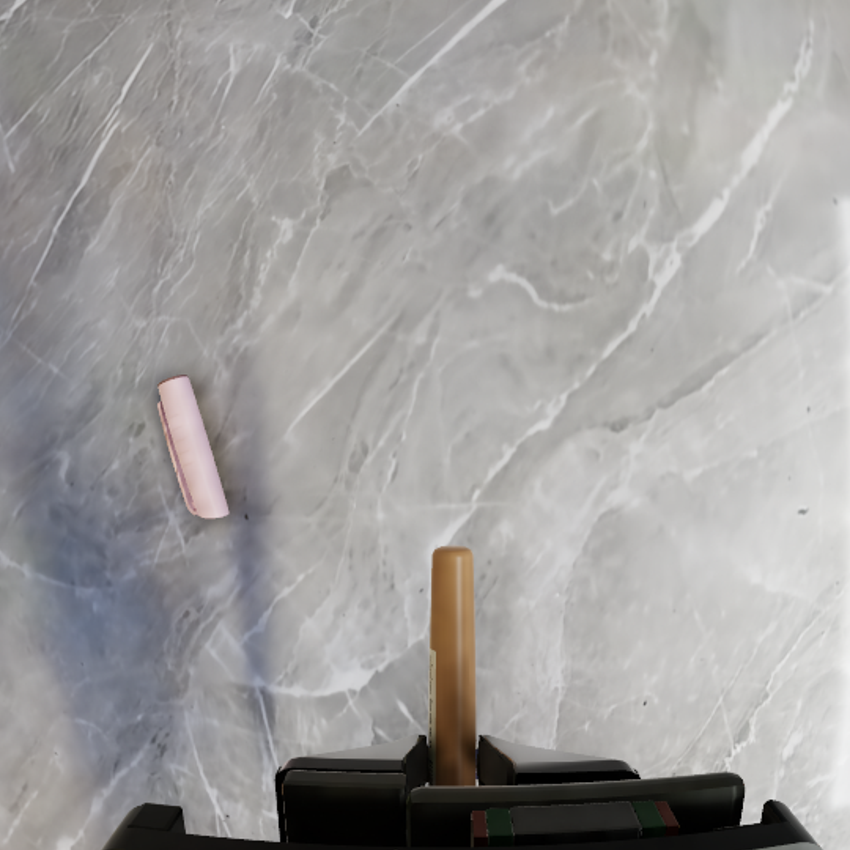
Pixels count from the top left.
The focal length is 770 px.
Q1. Looking at this wrist-camera photo, should the end effector go up or down to be pointed right at the pink pen cap located at [178, 392]?
A1. up

Q2. Am I to the right of the pink pen cap located at [178, 392], meaning I should slide left? Yes or no?
A2. yes

Q3. How far away along the pointing direction is the pink pen cap located at [178, 392] from the gripper fingertips?
A3. 114 millimeters

